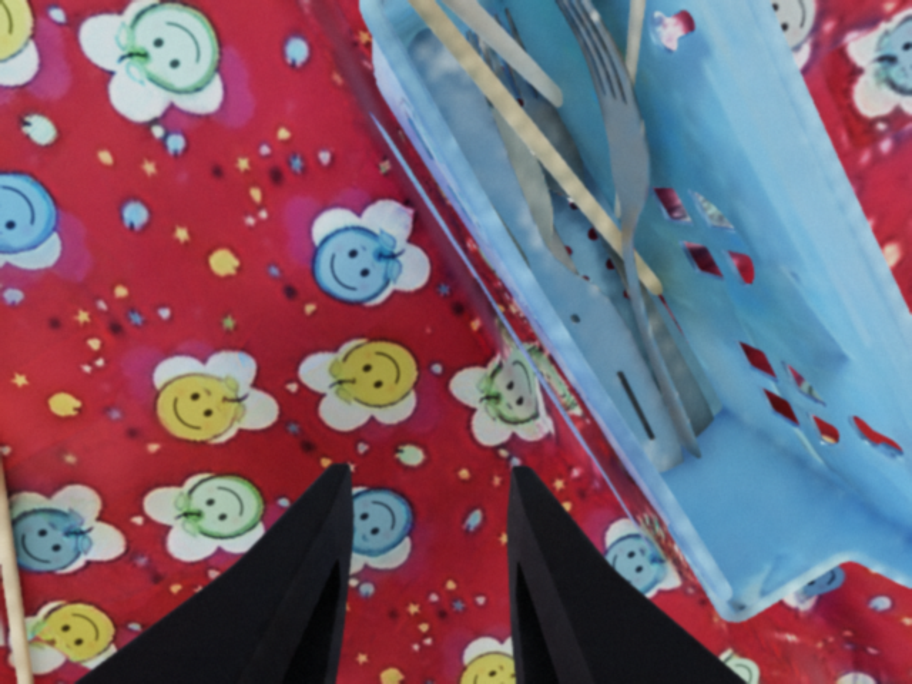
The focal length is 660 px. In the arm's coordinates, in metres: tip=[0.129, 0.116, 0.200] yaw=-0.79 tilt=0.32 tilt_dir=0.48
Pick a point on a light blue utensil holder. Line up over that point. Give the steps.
Light blue utensil holder: at (787, 171)
Spot straight below the gripper: (403, 325)
Offset right in the image: about 0.078 m
Offset up in the image: about 0.054 m
Image right, in the arm's axes = (cos(yaw), sin(yaw)) = (cos(-0.79), sin(-0.79)) = (0.704, -0.710)
Image up, in the arm's axes = (-sin(yaw), cos(yaw)) = (0.710, 0.704)
Move = offset right * image right + offset up * image up = 0.078 * (0.704, -0.710) + 0.054 * (0.710, 0.704) = (0.093, -0.017) m
New position = tip + move = (0.129, 0.116) + (0.093, -0.017) = (0.222, 0.099) m
Distance to move = sqrt(0.093^2 + (-0.017)^2) = 0.095 m
Lined up before moving (within 0.02 m)? 0.095 >= 0.02, so no
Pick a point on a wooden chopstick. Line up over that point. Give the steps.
Wooden chopstick: at (633, 30)
Spot straight below the gripper: (403, 325)
Offset right in the image: about 0.051 m
Offset up in the image: about 0.086 m
Image right, in the arm's axes = (cos(yaw), sin(yaw)) = (cos(-0.79), sin(-0.79)) = (0.704, -0.710)
Image up, in the arm's axes = (-sin(yaw), cos(yaw)) = (0.710, 0.704)
Move = offset right * image right + offset up * image up = 0.051 * (0.704, -0.710) + 0.086 * (0.710, 0.704) = (0.097, 0.024) m
New position = tip + move = (0.129, 0.116) + (0.097, 0.024) = (0.226, 0.140) m
Distance to move = sqrt(0.097^2 + 0.024^2) = 0.100 m
Lined up before moving (within 0.02 m)? 0.100 >= 0.02, so no
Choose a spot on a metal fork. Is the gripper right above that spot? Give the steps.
Metal fork: at (594, 42)
Spot straight below the gripper: (403, 325)
Offset right in the image: about 0.048 m
Offset up in the image: about 0.087 m
Image right, in the arm's axes = (cos(yaw), sin(yaw)) = (cos(-0.79), sin(-0.79)) = (0.704, -0.710)
Image up, in the arm's axes = (-sin(yaw), cos(yaw)) = (0.710, 0.704)
Move = offset right * image right + offset up * image up = 0.048 * (0.704, -0.710) + 0.087 * (0.710, 0.704) = (0.096, 0.027) m
New position = tip + move = (0.129, 0.116) + (0.096, 0.027) = (0.225, 0.143) m
Distance to move = sqrt(0.096^2 + 0.027^2) = 0.100 m
Lined up (within 0.02 m)? 0.100 >= 0.02, so no
